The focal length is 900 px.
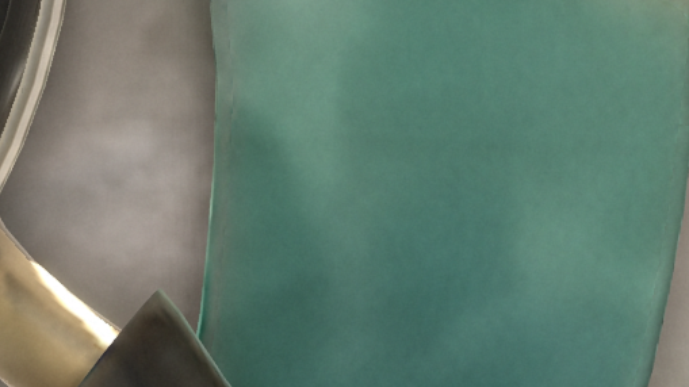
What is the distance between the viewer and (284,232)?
14.3 centimetres

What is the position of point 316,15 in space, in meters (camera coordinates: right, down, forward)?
(-0.004, -0.026, 0.134)

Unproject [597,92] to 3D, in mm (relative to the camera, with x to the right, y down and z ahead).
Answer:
(38, -15, 133)

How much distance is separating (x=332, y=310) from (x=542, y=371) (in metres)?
0.036

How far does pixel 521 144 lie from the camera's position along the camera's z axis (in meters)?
0.136

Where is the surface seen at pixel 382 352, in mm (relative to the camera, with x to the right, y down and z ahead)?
(6, 26, 147)

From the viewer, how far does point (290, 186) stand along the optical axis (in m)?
0.141

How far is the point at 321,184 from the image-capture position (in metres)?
0.141

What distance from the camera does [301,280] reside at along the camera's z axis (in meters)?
0.145

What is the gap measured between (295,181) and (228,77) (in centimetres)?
1.9

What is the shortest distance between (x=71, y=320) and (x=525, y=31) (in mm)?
76

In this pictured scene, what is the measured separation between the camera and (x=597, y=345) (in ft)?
0.468

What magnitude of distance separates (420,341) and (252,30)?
5.6 cm

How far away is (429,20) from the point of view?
133 millimetres

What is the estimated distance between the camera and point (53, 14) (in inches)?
4.74

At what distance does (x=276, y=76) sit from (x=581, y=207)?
5.1 centimetres

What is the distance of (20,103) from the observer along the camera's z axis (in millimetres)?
123
